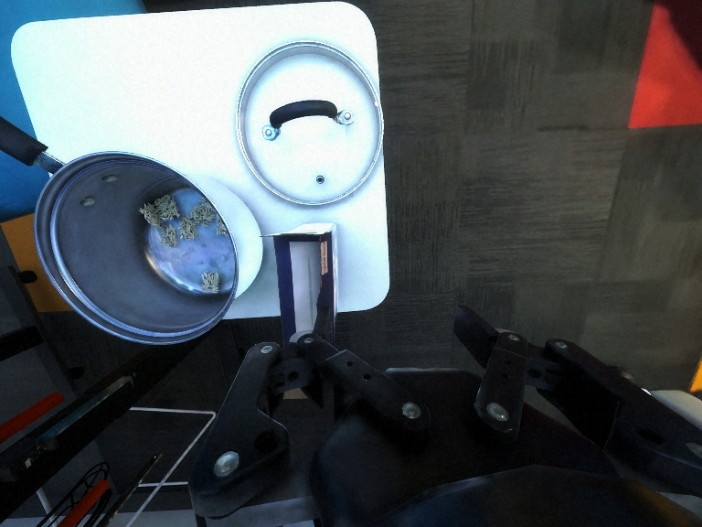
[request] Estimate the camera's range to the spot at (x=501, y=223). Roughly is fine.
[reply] It's roughly 92 centimeters from the lens.
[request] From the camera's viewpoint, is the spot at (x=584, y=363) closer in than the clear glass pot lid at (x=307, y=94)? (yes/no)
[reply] Yes.
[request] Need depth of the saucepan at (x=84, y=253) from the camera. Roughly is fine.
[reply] Its depth is about 23 centimeters.
